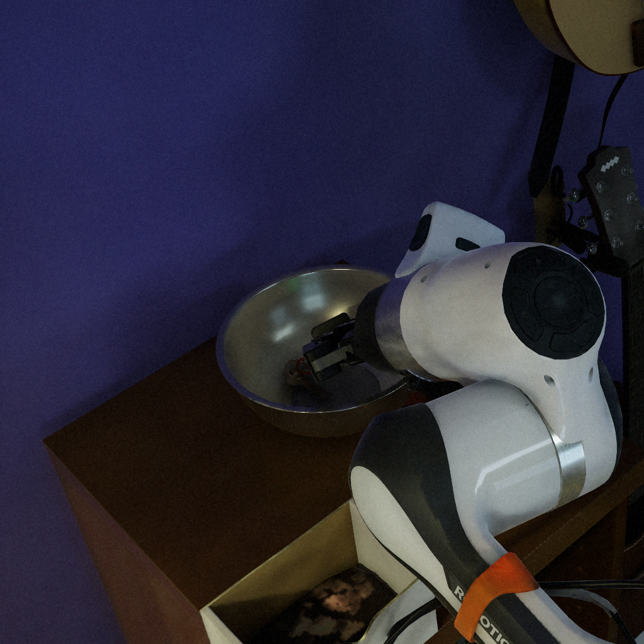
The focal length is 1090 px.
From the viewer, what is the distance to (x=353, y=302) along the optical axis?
1049 millimetres

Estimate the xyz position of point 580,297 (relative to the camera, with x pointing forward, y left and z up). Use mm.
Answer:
(659, -156, 15)

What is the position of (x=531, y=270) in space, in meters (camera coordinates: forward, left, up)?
(0.654, -0.125, 0.031)

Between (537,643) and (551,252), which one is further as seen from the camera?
(551,252)

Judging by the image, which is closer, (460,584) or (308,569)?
(460,584)

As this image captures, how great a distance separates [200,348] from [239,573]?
0.282m

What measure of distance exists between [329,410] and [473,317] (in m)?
0.249

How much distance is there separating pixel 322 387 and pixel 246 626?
0.286 metres

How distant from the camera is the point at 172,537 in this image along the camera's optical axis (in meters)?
0.907

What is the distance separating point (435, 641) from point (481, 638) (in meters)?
0.171

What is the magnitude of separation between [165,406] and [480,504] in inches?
17.54

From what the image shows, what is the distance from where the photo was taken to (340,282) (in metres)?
1.042

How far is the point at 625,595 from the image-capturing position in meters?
1.741

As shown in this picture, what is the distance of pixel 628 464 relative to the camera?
906 mm

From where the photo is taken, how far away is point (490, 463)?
66.4 centimetres

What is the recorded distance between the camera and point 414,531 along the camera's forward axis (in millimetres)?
654

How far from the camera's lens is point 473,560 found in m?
0.633

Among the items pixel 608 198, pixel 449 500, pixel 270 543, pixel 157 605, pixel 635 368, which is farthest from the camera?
pixel 635 368

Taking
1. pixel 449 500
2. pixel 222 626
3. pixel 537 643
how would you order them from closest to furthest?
1. pixel 537 643
2. pixel 449 500
3. pixel 222 626

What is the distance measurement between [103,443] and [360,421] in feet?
0.817

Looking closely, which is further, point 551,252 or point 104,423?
point 104,423

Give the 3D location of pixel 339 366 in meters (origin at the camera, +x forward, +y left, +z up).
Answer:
(0.879, -0.014, -0.036)

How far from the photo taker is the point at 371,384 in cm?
101.4
